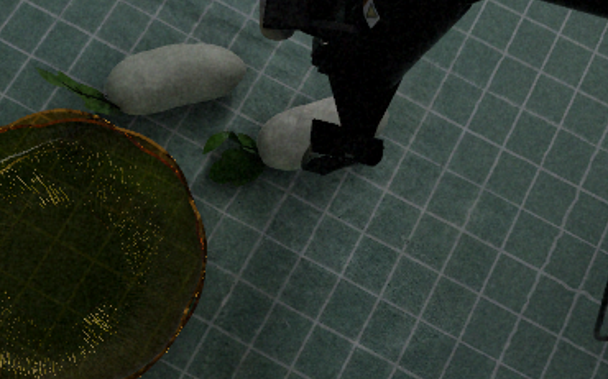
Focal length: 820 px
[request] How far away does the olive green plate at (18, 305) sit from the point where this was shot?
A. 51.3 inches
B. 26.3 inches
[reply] B
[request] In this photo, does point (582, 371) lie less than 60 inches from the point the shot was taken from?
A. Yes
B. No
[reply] A
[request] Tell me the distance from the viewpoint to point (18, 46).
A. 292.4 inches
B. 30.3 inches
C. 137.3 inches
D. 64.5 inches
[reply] B
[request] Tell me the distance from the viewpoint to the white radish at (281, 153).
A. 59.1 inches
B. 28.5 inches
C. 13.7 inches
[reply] B
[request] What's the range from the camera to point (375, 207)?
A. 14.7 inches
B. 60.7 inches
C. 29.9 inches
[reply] C
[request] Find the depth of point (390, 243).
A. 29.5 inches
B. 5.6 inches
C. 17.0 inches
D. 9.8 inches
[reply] A
